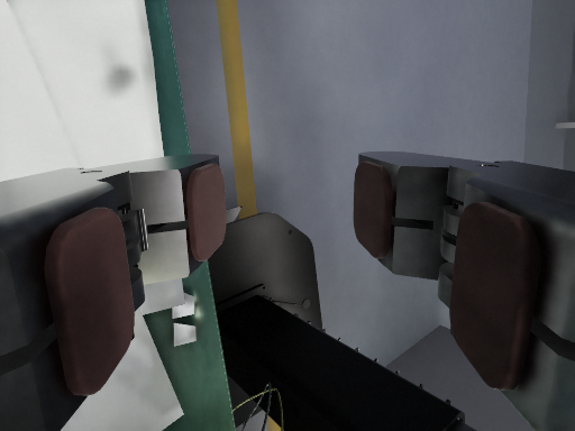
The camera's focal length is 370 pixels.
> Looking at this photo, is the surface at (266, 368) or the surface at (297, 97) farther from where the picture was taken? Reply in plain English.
Between the surface at (266, 368) and the surface at (297, 97), the object deeper in the scene is the surface at (297, 97).
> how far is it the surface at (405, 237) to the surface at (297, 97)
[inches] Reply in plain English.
The distance separating the surface at (405, 237) and the surface at (297, 97) is roughly 46.0 inches.
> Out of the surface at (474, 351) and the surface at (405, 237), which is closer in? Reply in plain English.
For the surface at (474, 351) versus the surface at (405, 237), closer to the camera is the surface at (474, 351).
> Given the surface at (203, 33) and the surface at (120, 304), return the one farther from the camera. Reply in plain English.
Of the surface at (203, 33) and the surface at (120, 304), the more remote from the camera is the surface at (203, 33).
